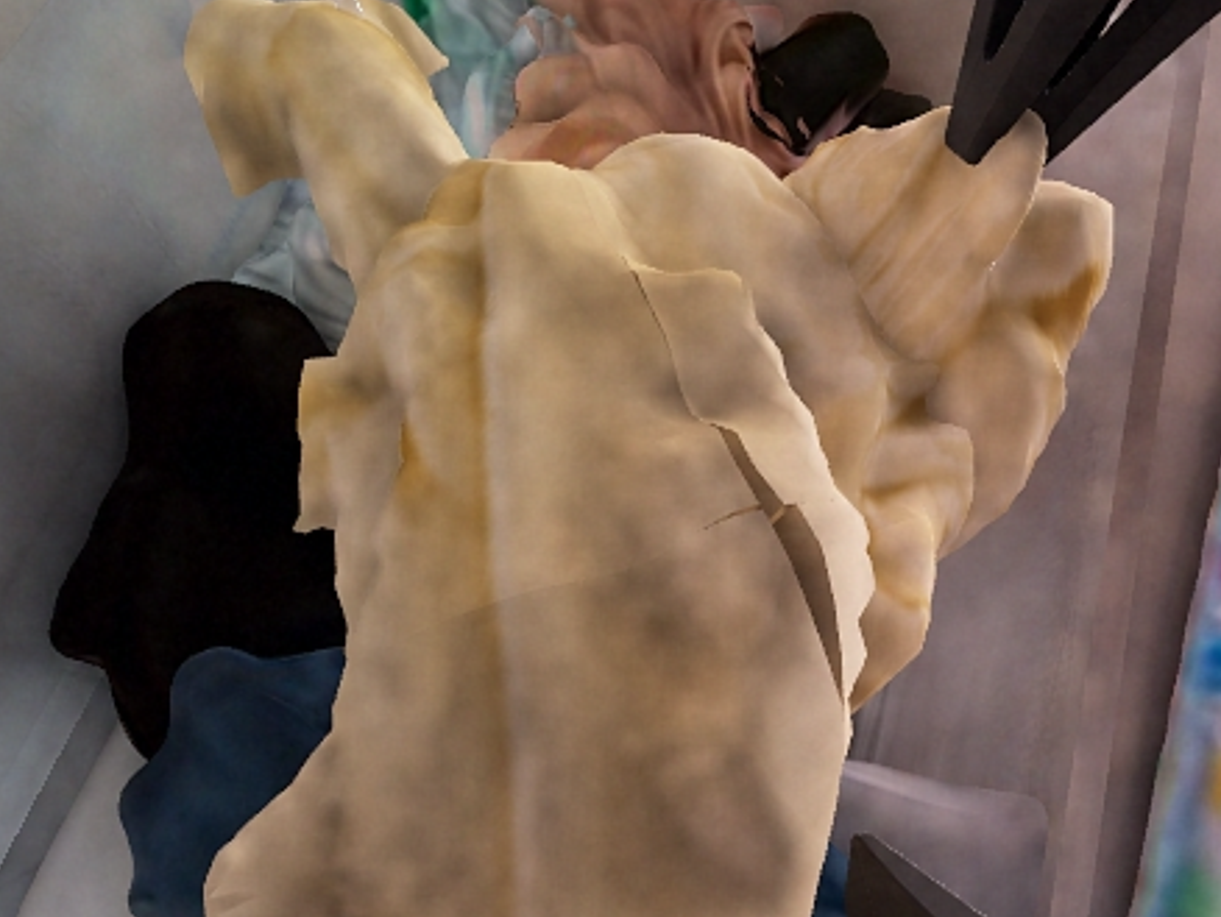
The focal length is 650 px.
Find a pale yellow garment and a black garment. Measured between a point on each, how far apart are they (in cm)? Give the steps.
Pale yellow garment: pixel (511, 770), depth ≈ 7.3 cm
Black garment: pixel (820, 59), depth ≈ 29.0 cm
Gap across the image ≈ 24.5 cm
Depth gap = 29.0 - 7.3 = 21.7 cm
Total distance = √(gap across the image² + depth gap²) = √(24.5² + 21.7²) = 32.7 cm
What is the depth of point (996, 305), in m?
0.14
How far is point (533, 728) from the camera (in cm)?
7.3
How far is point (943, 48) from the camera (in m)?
0.32
